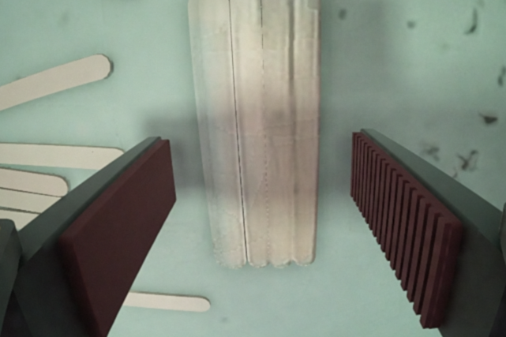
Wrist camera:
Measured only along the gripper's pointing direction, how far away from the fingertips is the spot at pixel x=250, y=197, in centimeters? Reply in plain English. Moving straight along its axis, the tool tip reaches the level of the spot at pixel x=250, y=197 after 2.0 cm.
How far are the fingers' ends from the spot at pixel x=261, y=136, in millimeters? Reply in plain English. The spot at pixel x=261, y=136 is located 17 mm from the end effector's fingertips.
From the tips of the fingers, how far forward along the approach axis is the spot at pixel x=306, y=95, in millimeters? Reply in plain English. For the fingertips to be even with the spot at pixel x=306, y=95, the arm must advance 15 mm.
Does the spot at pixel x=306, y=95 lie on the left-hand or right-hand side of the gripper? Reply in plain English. Aligning the TCP with the spot at pixel x=306, y=95 requires a shift to the right.
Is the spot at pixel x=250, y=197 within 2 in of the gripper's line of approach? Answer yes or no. Yes
